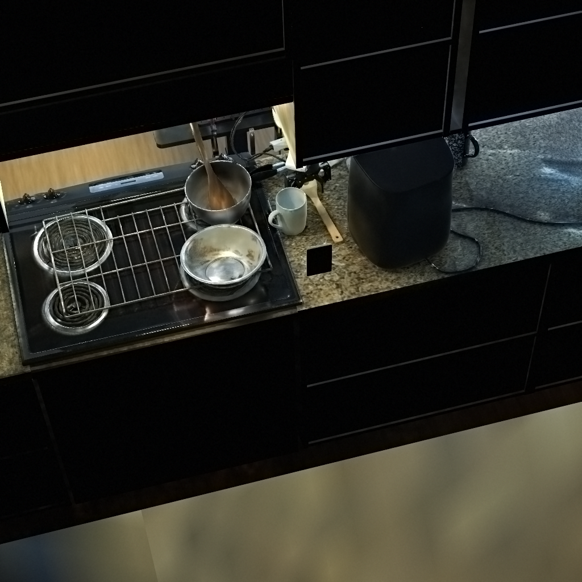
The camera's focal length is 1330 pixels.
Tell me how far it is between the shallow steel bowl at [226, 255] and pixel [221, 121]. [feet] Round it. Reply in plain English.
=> Straight-line distance, the shallow steel bowl at [226, 255] to pixel [221, 121]: 2 ft.
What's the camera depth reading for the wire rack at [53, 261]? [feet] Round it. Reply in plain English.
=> The wire rack at [53, 261] has a depth from the camera of 13 ft.
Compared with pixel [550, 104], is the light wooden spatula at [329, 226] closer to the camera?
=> Nope
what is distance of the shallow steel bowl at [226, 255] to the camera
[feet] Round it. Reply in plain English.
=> The scene depth at the shallow steel bowl at [226, 255] is 13 ft.
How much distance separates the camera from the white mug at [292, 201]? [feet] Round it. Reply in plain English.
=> The white mug at [292, 201] is at a depth of 13 ft.
